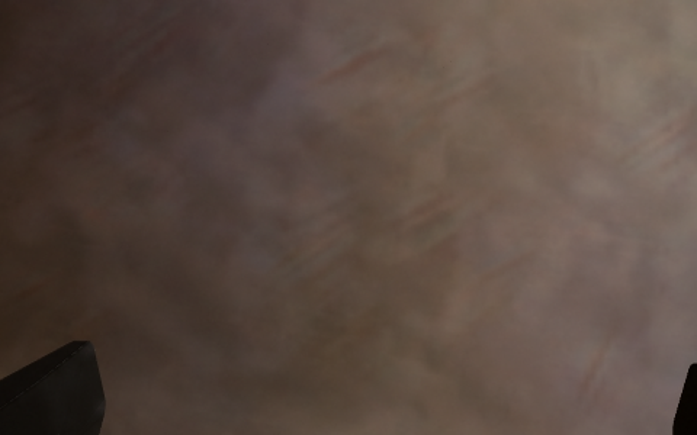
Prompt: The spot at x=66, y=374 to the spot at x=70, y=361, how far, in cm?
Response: 0.2cm

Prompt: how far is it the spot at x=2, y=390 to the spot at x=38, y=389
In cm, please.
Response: 0.5cm

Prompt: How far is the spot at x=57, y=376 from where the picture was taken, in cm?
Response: 10.5cm

